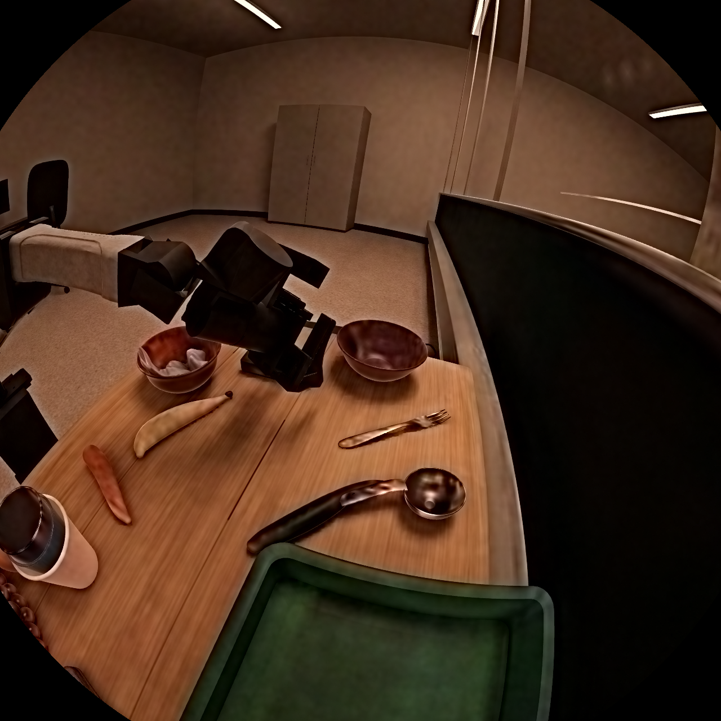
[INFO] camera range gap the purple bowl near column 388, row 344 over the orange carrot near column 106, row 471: 329mm
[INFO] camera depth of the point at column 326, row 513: 282mm
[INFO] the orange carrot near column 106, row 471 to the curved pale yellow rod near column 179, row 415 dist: 133mm
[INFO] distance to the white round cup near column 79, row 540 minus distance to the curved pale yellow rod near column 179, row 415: -198mm
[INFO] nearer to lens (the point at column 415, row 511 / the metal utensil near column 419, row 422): The point at column 415, row 511
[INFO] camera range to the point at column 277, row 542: 249mm
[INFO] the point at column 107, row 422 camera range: 326mm
